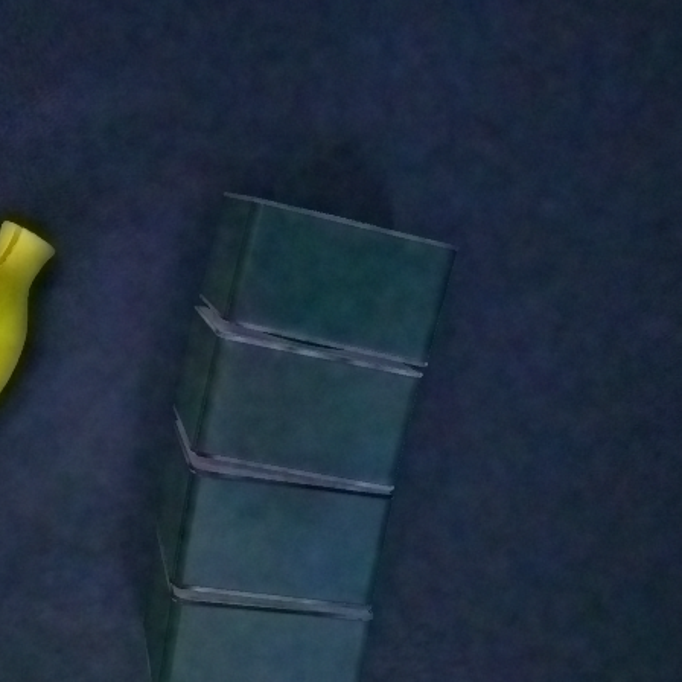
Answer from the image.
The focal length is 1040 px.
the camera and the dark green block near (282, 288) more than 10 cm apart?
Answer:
Yes
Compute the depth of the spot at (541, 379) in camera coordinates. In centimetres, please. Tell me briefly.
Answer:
23.2 cm.
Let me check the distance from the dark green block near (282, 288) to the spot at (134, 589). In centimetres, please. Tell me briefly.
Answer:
That's roughly 8.2 cm.
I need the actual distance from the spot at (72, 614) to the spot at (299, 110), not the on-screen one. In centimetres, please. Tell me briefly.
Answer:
Just about 11.5 cm.
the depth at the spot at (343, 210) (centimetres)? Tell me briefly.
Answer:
Around 21.5 cm.
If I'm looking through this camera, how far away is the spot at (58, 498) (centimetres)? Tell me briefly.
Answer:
Somewhere near 21.0 cm.
